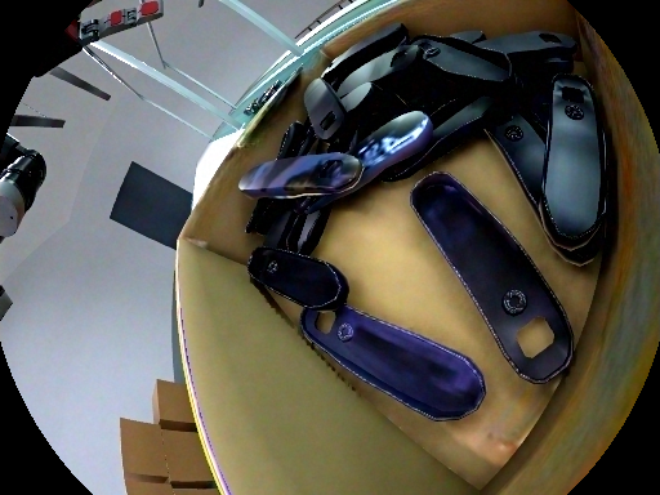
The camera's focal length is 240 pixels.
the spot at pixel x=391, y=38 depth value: 121 mm
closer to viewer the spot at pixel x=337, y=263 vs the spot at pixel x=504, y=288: the spot at pixel x=504, y=288
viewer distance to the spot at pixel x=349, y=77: 162 mm
